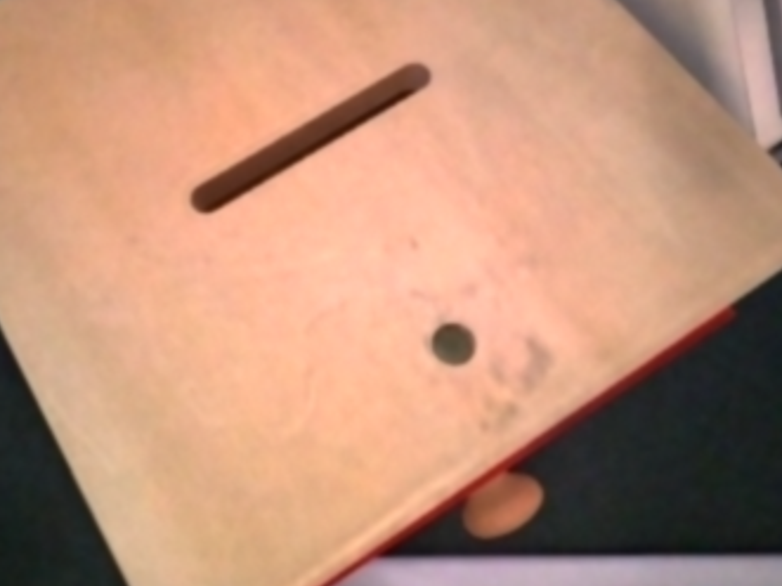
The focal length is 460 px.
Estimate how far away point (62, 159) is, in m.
0.100
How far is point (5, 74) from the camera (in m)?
0.106
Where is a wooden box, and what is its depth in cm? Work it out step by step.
Pixel: (249, 398)
Edges: (25, 375), (671, 56)
Apparent size = sqrt((671 - 25)^2 + (375 - 56)^2) = 720 px
Actual size: about 15.0 cm
Depth = focal length * actual size / apparent size = 460 * 15.0 / 720 = 9.6 cm
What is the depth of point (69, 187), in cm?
9.9
